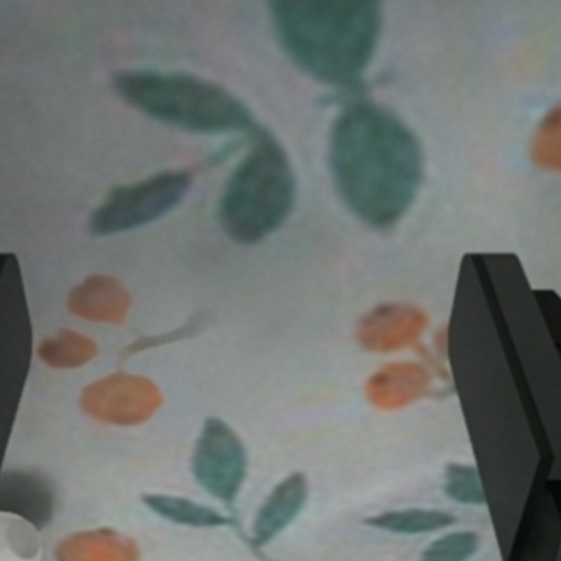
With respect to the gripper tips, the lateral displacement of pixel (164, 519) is 2.8 centimeters to the left.
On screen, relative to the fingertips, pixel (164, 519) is lower.
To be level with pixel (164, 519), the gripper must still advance 7.7 centimeters.
